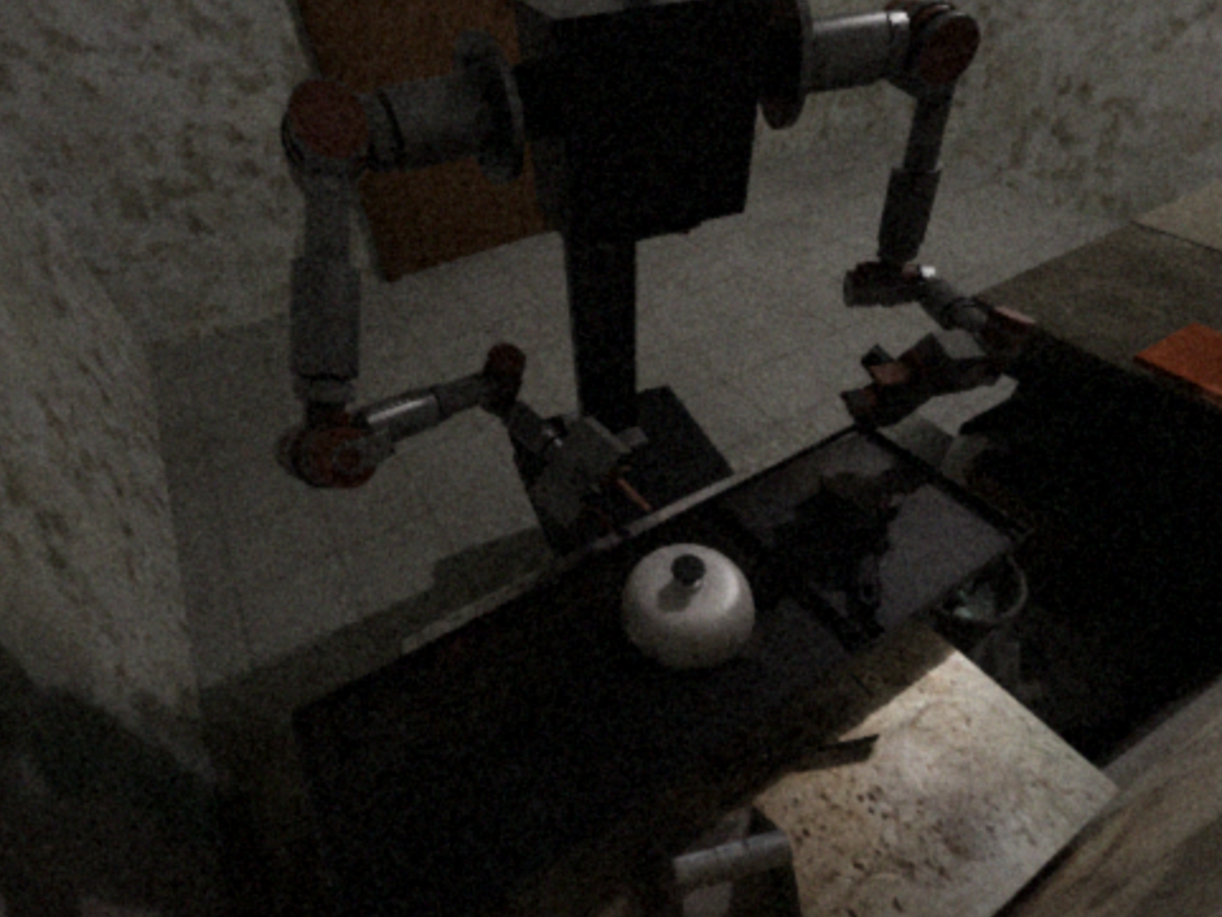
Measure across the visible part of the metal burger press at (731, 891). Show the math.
Actual size ≈ 12.4 cm
Edges: (665, 908), (794, 875)
Apparent size = sqrt((794 - 665)^2 + (908 - 875)^2) = 133 px
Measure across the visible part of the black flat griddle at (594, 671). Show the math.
Actual size ≈ 88.6 cm
Edges: (323, 858), (912, 454)
Apparent size = sqrt((912 - 323)^2 + (858 - 454)^2) = 714 px
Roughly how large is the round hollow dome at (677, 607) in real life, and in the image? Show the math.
Actual size ≈ 15.5 cm
Edges: (620, 607), (753, 607)
Apparent size = 753 - 620 = 133 px
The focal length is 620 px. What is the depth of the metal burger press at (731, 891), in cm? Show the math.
Distance = focal length * actual size / apparent size = 620 * 12.4 / 133 = 57.8 cm
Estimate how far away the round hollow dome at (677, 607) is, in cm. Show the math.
Distance = focal length * actual size / apparent size = 620 * 15.5 / 133 = 72.3 cm
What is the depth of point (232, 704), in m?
1.563
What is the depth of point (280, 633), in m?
1.698
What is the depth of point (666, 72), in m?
0.788
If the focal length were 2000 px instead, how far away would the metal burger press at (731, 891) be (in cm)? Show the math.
Distance = focal length * actual size / apparent size = 2000 * 12.4 / 133 = 186.5 cm
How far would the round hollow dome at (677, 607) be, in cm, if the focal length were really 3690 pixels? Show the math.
Distance = focal length * actual size / apparent size = 3690 * 15.5 / 133 = 430.0 cm
